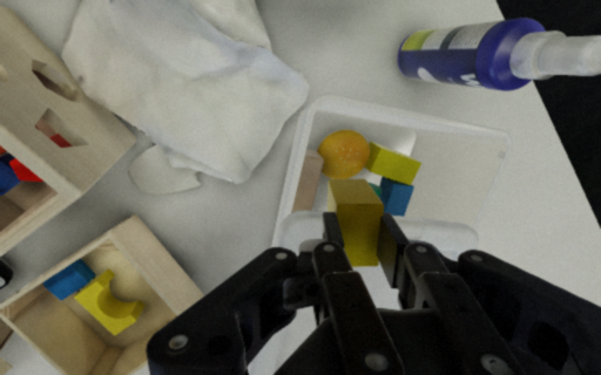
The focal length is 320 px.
Q: Give me the depth of the flat off-white scrap at x=154, y=174.
A: about 336 mm
Q: Give me the depth of the surface at x=197, y=20.
A: about 221 mm
Q: Give me the depth of the clear container at x=466, y=154.
A: about 328 mm
Q: Give me the depth of the round orange toy at x=338, y=161.
A: about 353 mm
Q: Give me the depth of the surface at x=417, y=96.
A: about 372 mm
Q: Give me the depth of the white crumpled tissue paper at x=221, y=80.
A: about 278 mm
Q: If I drew a straight line from the flat off-white scrap at x=154, y=174 to the white crumpled tissue paper at x=221, y=80, how long would it be?
A: about 131 mm
Q: Find the depth of the yellow block at x=96, y=298.
A: about 329 mm
